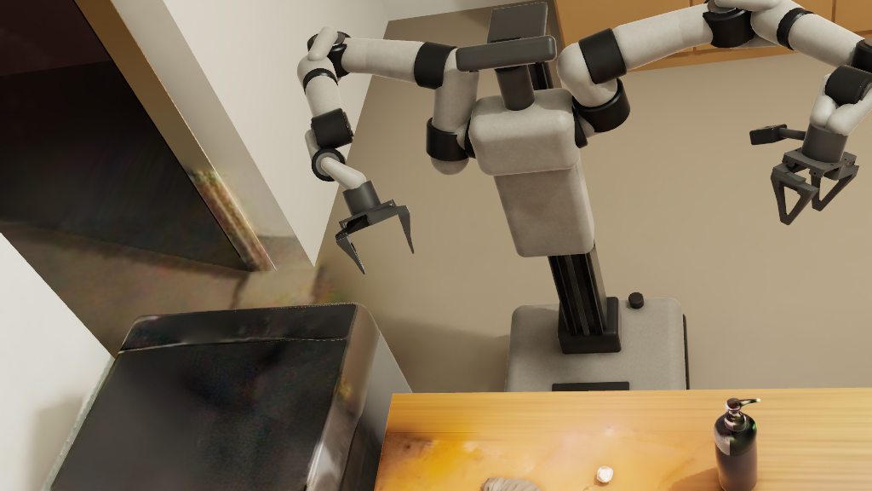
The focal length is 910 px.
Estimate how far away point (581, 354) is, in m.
2.439
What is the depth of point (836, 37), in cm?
135.8
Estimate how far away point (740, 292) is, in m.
2.674
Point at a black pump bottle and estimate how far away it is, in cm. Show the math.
Location: (727, 447)
Edge pixels: (714, 443), (756, 445)
Size in pixels = √((756 − 714)² + (445 − 443)²) = 42 px
True size ≈ 6.1 cm
Depth = focal length × true size / size in pixels = 910 × 6.1 / 42 = 132.2 cm
